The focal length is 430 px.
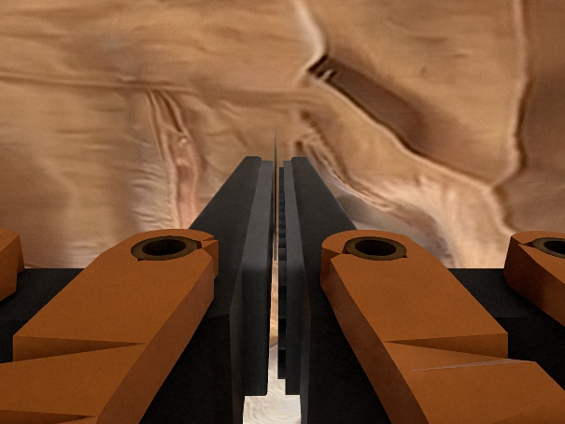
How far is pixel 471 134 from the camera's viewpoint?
0.124 metres

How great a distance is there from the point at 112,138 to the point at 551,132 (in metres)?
0.134

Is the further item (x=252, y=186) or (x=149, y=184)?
(x=149, y=184)

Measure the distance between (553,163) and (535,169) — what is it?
10 mm

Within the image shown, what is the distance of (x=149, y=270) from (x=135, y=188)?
9.3cm

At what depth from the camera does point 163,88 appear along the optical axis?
4.20 inches

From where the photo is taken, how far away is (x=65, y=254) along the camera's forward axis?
12.2cm

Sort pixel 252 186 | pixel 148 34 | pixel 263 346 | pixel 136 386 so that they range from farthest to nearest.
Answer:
pixel 148 34, pixel 252 186, pixel 263 346, pixel 136 386

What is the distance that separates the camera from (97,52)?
0.108 meters

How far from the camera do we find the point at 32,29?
0.102m

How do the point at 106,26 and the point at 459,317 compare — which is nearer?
the point at 459,317

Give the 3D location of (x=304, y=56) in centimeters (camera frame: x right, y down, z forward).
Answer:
(0.6, -4.1, 11.7)

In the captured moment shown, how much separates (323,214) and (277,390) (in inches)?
3.64

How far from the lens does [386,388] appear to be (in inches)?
1.03

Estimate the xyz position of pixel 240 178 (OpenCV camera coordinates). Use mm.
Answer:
(-8, -7, 87)

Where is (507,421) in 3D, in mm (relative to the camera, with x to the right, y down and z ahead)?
(11, 10, 21)

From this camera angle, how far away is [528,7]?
113mm

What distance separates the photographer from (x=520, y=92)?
131mm

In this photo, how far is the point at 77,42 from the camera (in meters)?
0.106

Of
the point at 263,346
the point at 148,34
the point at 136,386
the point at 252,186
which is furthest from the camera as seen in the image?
the point at 148,34

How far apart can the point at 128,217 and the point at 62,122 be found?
3.0 centimetres

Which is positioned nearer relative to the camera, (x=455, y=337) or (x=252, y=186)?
(x=455, y=337)

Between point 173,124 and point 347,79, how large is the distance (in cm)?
4.8
